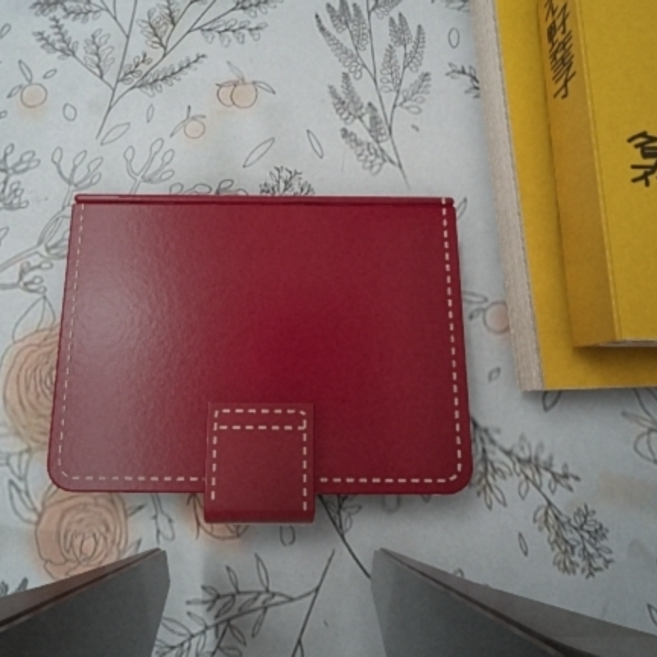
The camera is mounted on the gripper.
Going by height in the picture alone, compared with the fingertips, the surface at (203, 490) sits higher.
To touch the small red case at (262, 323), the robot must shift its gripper 0.2 cm left, 4.9 cm up and 3.1 cm forward.
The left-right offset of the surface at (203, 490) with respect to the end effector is 1.7 cm left.
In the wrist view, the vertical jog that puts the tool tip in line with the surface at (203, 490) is 1.3 cm up.
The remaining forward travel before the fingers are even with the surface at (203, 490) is 0.9 cm.
